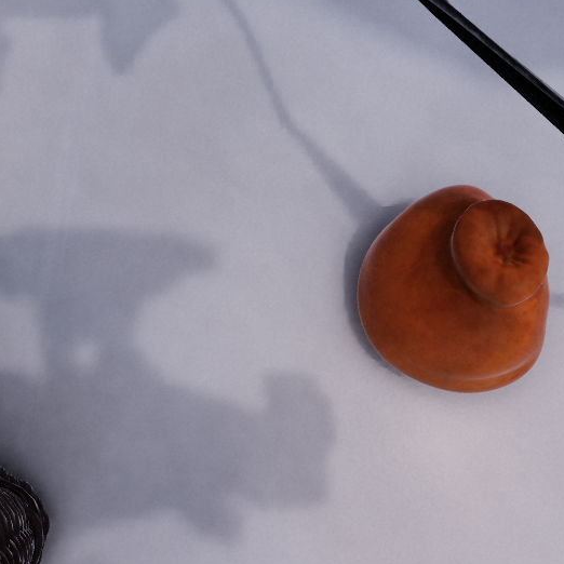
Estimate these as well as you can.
Next: the orange fruit seen at <444, 295> or the spot at <59, 112>, which is closer to the camera? Return JSON.
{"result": "orange fruit seen at <444, 295>"}
Identify whichever of the spot at <218, 104> and the spot at <4, 517> lies farther from the camera. Return JSON.
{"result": "spot at <218, 104>"}
Quick one: depth of the spot at <247, 252> in cm? Return JSON.
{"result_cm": 20.9}
Say the depth of the spot at <108, 344>. (in cm) Return JSON.
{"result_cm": 20.1}
please estimate depth for the spot at <459, 511>
(in cm) Return JSON.
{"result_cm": 17.7}
What's the camera depth reading for the spot at <297, 135> in cm? Return JSON.
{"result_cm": 22.3}
What's the length of the vector from the spot at <4, 517> to the spot at <459, 511> in cm? Return JSON.
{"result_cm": 18.7}
